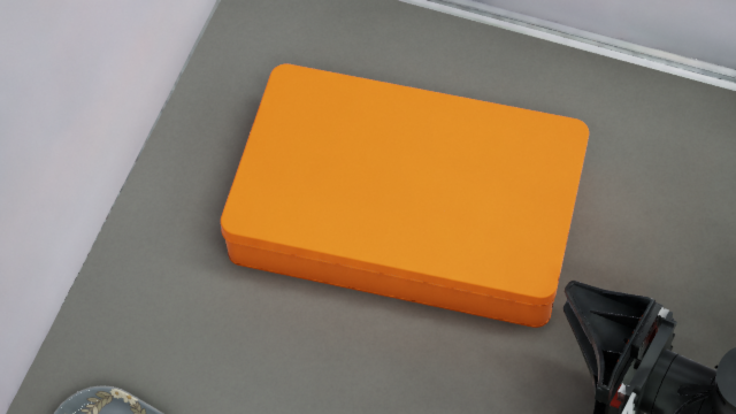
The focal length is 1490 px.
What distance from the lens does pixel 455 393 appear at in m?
1.379

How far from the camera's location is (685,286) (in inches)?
56.20

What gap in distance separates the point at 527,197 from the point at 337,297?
205mm

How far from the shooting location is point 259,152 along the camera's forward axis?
144.2 cm

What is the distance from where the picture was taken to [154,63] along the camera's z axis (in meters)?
1.507

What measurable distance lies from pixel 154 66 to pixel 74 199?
18.1 centimetres

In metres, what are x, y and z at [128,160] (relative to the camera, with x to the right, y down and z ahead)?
(-0.243, -0.047, 1.512)

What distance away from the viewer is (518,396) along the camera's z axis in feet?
4.514

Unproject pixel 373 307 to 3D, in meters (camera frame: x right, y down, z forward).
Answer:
(0.005, 0.096, 1.426)

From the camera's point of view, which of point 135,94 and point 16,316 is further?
point 135,94

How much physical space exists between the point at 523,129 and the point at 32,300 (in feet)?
1.620

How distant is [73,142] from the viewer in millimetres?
1364

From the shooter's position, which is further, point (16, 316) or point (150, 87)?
point (150, 87)

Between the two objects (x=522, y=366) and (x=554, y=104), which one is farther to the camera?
(x=554, y=104)

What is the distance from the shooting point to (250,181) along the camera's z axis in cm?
142.5

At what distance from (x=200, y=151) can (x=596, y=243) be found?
0.410 m

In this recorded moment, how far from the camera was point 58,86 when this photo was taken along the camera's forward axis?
1.299 meters
